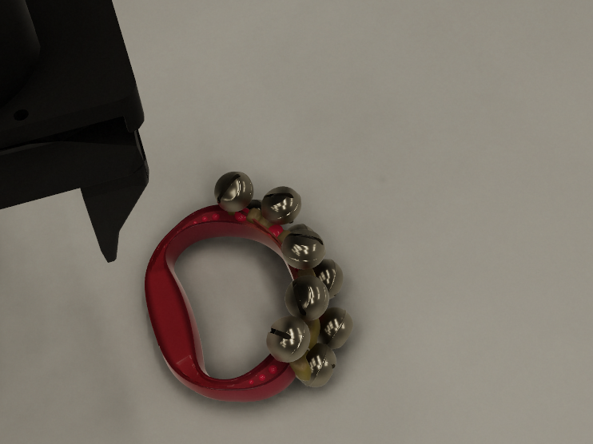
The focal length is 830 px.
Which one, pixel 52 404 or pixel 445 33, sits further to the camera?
pixel 445 33

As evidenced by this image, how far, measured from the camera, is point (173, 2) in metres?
0.535

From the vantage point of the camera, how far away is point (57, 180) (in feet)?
0.746

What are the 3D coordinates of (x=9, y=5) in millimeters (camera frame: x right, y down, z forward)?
(-72, -54, 204)

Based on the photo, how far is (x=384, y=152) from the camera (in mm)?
450

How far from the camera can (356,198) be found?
1.415 feet

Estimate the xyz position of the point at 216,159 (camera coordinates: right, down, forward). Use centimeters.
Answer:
(-4.3, -3.4, 45.1)

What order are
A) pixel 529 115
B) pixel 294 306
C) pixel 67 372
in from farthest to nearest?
pixel 529 115
pixel 67 372
pixel 294 306

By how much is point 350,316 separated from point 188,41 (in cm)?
22.7

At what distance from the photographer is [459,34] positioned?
505 millimetres

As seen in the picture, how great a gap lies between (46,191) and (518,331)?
23.6 cm

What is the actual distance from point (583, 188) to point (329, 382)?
168 millimetres

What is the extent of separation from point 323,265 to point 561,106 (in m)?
0.176

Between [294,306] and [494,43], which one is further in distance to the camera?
[494,43]

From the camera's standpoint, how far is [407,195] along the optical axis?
0.432 meters

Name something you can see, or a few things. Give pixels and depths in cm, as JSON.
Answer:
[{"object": "handbell", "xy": [317, 275], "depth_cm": 38.2}]

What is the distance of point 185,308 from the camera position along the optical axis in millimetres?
374

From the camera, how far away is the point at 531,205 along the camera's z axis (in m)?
0.425
